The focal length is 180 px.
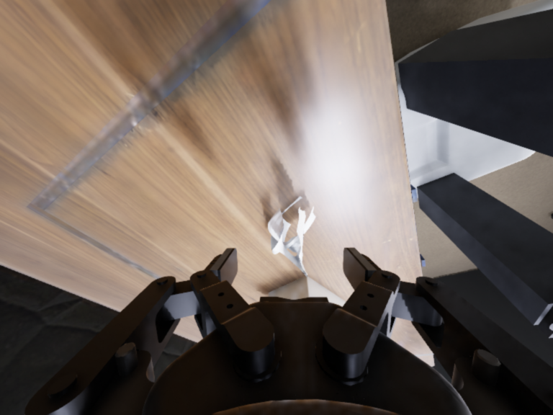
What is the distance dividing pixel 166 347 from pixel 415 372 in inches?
30.17

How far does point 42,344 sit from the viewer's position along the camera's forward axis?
0.374 m

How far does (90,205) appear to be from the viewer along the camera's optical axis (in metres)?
0.257

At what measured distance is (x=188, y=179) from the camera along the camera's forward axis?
8.89 inches

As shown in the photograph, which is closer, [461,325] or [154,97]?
[461,325]

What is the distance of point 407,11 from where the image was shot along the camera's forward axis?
72.2cm

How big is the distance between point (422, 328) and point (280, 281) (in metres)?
0.308

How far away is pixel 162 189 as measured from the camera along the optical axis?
0.776 feet

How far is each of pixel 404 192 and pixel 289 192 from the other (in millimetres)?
147

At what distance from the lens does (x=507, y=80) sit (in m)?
0.293

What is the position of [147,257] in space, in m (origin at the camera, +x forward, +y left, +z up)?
(0.332, 0.242, -0.094)

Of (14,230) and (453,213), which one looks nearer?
(14,230)

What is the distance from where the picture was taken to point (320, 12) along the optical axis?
0.436 feet

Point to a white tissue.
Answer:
[278,225]

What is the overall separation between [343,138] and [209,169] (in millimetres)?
157

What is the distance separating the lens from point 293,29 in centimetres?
13.9

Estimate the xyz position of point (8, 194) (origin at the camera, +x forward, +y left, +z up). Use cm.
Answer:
(24.9, 37.6, 1.9)

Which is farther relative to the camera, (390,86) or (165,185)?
(165,185)
